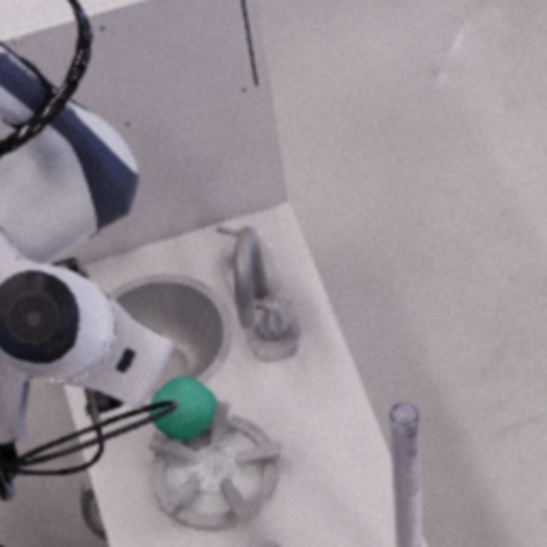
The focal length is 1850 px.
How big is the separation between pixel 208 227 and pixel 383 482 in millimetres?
386

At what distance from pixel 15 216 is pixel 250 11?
501 mm

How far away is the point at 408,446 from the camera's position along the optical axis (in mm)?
1548

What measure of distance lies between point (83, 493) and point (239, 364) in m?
0.241

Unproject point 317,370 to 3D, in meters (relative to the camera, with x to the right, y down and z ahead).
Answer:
(0.048, 0.104, 1.979)

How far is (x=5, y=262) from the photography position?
140.4cm

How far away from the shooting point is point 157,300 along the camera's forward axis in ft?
6.835

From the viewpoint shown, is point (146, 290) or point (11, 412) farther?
point (146, 290)

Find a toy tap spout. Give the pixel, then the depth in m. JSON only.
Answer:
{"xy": [243, 277], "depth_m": 1.869}

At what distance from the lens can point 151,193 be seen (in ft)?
6.647

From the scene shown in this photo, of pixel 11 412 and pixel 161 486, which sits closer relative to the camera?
pixel 11 412

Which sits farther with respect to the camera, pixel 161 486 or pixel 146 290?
pixel 146 290

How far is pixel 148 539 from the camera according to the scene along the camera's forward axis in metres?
1.885

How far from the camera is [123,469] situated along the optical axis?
1.934m

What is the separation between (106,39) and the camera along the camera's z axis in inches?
71.55

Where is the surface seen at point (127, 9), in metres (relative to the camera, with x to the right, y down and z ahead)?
(-0.141, -0.256, 1.794)

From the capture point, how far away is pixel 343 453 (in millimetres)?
1919

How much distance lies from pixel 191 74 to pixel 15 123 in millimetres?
537
